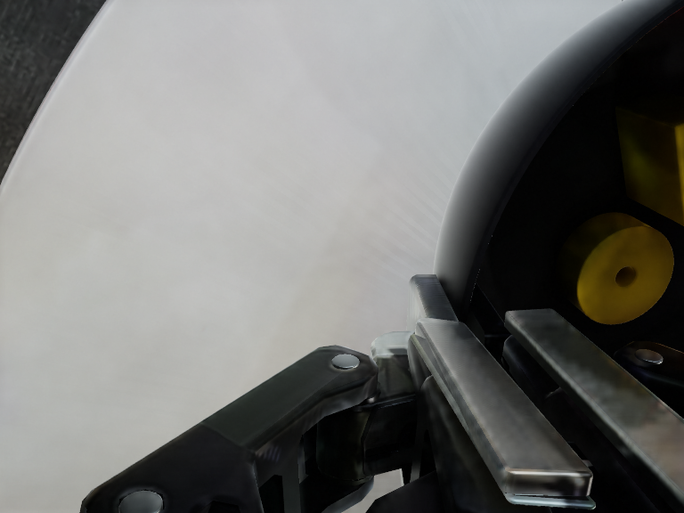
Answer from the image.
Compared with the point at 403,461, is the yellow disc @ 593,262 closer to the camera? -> Nope.
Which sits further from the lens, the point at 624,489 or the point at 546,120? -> point at 546,120
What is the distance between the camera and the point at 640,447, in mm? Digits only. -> 86
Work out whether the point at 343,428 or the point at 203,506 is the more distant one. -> point at 343,428
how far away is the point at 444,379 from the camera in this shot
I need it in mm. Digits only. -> 101
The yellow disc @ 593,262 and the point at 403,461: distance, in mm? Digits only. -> 117
